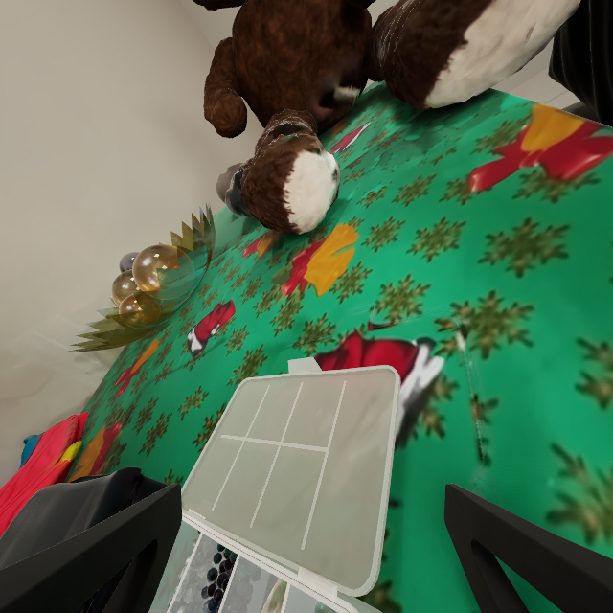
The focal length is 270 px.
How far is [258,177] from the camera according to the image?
311 mm

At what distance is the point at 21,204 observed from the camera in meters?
0.603

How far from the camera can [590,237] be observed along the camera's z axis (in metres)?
0.141

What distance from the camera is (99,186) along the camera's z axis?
0.769 meters

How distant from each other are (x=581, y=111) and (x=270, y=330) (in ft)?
2.881

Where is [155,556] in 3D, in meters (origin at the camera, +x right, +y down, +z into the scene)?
(-0.042, 0.070, 0.075)

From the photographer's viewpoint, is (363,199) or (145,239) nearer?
(363,199)

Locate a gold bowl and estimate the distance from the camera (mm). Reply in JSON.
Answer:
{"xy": [197, 264], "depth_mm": 476}

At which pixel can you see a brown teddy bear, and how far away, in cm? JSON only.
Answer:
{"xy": [428, 63], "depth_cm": 29.0}

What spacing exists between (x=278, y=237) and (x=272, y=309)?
0.183m

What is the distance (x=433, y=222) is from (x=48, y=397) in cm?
72.4

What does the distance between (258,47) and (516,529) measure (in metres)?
0.771

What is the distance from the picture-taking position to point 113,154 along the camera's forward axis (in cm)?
84.8

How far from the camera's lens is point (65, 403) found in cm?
53.8

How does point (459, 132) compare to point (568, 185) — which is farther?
point (459, 132)

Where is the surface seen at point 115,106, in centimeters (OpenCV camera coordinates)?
(-66.5, -69.5, 92.7)

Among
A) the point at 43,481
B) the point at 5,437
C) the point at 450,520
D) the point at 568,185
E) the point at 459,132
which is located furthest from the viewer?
the point at 5,437

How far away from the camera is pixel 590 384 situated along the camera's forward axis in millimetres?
107

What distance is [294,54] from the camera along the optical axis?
0.537 metres
